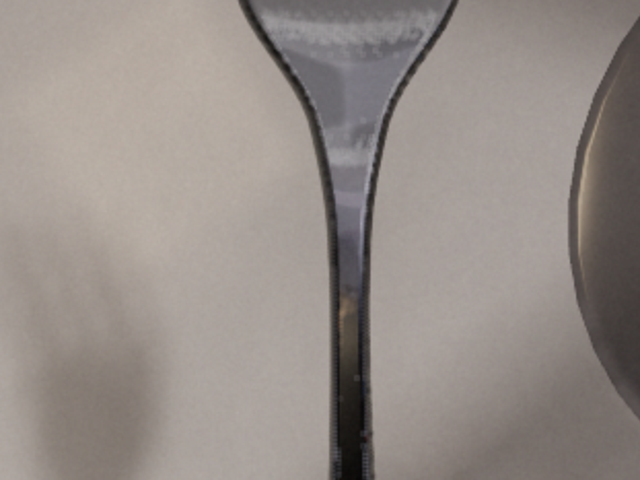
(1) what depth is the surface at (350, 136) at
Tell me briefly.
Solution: The surface at (350, 136) sits 13.9 cm from the camera.
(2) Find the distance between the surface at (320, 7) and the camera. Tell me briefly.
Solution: The surface at (320, 7) appears at a camera distance of 14.1 cm.
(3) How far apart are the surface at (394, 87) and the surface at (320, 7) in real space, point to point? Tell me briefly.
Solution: The surface at (394, 87) and the surface at (320, 7) are 1.0 cm apart.
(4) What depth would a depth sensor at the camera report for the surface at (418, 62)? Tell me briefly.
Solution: From where the picture was taken, the surface at (418, 62) is about 14.0 cm away.
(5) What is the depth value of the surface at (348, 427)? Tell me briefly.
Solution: Relative to the camera, the surface at (348, 427) sits at a depth of 14.1 cm.
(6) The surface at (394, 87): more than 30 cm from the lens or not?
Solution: nope
